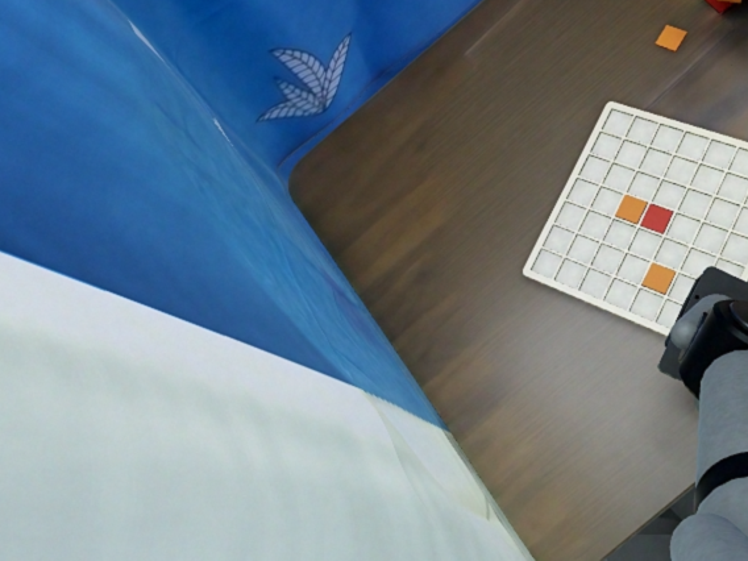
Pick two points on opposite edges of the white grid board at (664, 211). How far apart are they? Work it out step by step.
Real size ≈ 22.0 cm
Opposite edges: (617, 315), (703, 129)
Size in the image = √((703 - 617)² + (315 - 129)²) = 205 px
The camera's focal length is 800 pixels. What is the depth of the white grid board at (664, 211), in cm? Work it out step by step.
Depth = focal length · real size / size in the image = 800 · 22.0 / 205 = 85.9 cm
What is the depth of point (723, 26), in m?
0.885
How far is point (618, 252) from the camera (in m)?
0.845
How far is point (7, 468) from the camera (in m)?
0.280
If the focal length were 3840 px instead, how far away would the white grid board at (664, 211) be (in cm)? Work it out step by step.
Depth = focal length · real size / size in the image = 3840 · 22.0 / 205 = 412.1 cm
